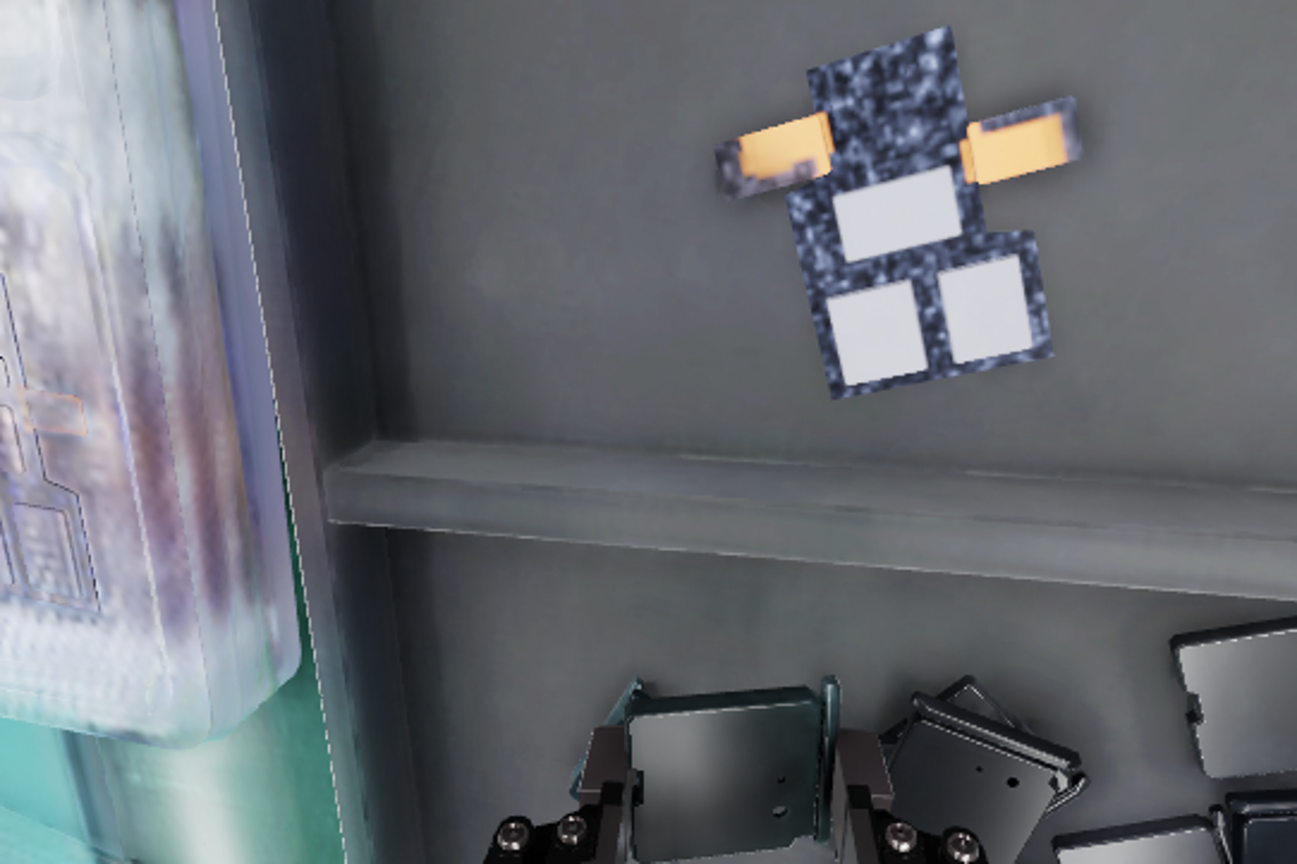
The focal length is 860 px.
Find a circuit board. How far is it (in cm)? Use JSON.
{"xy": [927, 293], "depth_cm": 18.5}
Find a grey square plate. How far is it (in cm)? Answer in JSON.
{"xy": [733, 752], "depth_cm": 16.3}
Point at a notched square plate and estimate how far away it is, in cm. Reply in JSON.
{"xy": [1247, 721], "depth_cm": 19.6}
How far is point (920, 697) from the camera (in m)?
0.20
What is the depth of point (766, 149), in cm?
18.0
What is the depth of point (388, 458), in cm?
21.7
